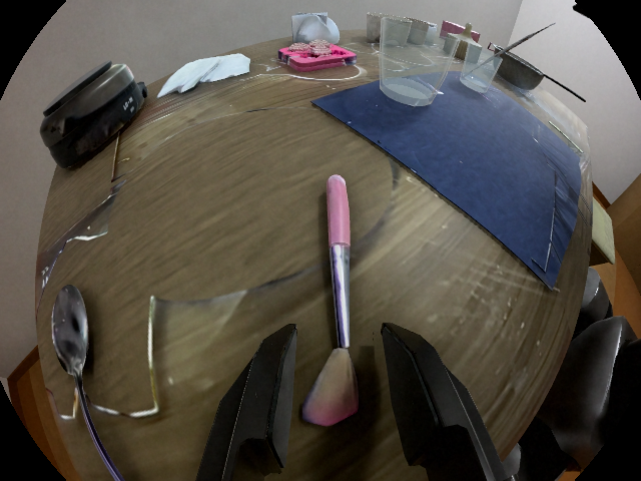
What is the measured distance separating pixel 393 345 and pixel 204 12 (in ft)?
2.500

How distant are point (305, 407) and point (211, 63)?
14.59 inches

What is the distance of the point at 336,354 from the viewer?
0.088 m

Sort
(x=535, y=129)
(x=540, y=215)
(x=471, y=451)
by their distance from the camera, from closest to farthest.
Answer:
(x=471, y=451), (x=540, y=215), (x=535, y=129)

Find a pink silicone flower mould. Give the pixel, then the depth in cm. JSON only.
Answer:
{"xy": [341, 56], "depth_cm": 23.6}

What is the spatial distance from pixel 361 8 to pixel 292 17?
0.637 meters

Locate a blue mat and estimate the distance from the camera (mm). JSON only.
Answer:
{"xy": [504, 184], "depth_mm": 144}

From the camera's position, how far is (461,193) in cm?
13.6

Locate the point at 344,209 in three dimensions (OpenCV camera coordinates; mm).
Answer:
(11, -15, 116)

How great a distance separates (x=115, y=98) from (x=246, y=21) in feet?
1.819

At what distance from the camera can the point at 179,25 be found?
1.178 feet

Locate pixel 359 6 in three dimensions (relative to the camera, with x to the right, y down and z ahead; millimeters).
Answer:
(141, -856, 577)

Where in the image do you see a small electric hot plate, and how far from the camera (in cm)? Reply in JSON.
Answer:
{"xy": [102, 106], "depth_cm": 14.7}

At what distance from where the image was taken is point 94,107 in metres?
0.139

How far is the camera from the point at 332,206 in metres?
0.117

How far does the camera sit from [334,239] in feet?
0.358

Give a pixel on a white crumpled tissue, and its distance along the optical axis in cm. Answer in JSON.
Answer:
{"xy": [226, 70], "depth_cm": 23.3}

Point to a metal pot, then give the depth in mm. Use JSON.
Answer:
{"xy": [519, 78], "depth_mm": 276}

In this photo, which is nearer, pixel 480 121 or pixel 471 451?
pixel 471 451

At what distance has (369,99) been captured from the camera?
7.58 inches

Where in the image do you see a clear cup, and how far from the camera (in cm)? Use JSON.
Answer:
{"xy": [479, 69], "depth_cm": 20.8}

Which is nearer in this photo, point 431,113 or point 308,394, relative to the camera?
point 308,394

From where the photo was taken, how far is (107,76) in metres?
0.139
